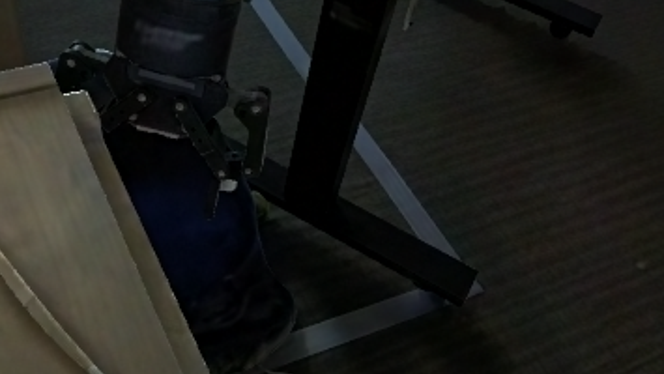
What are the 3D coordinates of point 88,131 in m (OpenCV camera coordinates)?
(-0.149, -0.034, 0.439)

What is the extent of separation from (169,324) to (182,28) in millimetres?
177

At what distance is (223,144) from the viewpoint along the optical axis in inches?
20.27

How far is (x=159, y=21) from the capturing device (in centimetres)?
43.2

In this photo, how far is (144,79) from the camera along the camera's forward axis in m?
0.477

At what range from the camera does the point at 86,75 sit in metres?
0.475

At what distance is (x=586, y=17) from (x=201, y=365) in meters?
1.562

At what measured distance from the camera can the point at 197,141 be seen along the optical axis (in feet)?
1.617

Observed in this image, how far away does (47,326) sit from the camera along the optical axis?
31.7cm

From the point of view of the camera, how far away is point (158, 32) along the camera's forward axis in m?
0.435

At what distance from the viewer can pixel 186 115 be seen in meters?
0.483

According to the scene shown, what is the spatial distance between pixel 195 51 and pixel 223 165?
9.1 cm

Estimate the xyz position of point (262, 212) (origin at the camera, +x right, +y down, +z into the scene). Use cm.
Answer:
(-11.9, 4.3, 123.6)

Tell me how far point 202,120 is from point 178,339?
0.570 ft

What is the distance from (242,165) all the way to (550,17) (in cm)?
137.8

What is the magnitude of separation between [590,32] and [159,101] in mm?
1421

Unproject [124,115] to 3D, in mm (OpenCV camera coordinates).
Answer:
(-139, -48, 483)

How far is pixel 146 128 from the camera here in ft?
1.627
